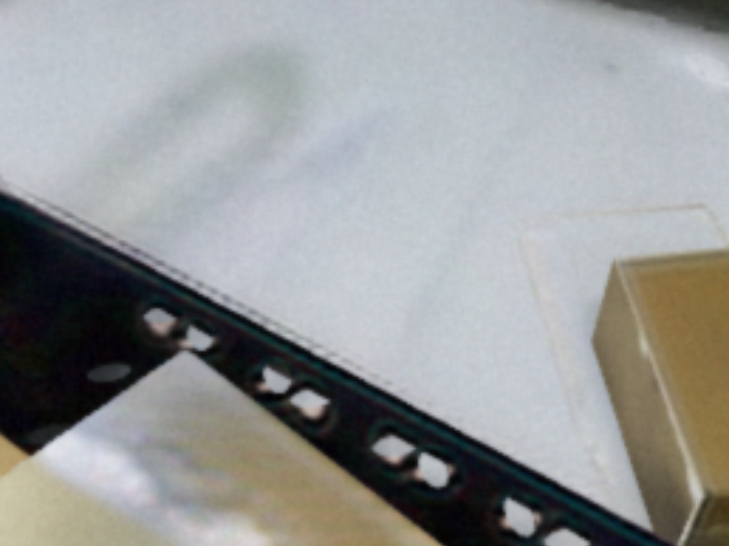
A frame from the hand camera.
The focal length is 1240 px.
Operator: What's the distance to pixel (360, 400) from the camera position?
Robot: 54.3 centimetres
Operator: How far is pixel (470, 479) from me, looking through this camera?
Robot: 51.7 centimetres
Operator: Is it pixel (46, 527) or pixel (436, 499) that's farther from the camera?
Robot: pixel (436, 499)
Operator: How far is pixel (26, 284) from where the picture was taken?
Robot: 58.1 centimetres
